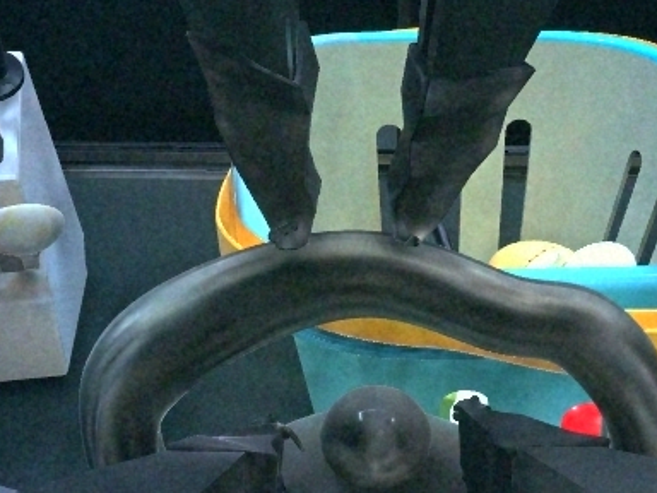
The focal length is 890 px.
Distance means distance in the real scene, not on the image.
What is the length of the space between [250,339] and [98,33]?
483mm

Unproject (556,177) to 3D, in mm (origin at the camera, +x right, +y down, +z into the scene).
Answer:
(109, -33, 424)

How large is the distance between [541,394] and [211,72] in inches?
5.70

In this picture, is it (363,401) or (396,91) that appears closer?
(363,401)

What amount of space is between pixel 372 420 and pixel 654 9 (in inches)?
19.12

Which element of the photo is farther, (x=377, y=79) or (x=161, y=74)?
(x=161, y=74)

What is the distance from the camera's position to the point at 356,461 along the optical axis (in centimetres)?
15.1

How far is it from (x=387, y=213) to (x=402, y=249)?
1.331ft

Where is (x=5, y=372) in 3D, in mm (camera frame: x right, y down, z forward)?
(-134, 52, 378)

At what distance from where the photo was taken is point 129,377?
0.466 feet

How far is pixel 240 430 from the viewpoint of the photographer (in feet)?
0.479

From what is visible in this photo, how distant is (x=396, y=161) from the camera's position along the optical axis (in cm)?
13.4

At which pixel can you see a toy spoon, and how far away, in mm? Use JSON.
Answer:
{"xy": [9, 235], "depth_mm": 319}

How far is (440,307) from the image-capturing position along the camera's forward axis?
14.0 cm

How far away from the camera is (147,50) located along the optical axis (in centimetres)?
58.4

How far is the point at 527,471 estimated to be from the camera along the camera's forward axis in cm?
12.0

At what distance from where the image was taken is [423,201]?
0.127 m

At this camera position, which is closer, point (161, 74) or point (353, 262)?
point (353, 262)
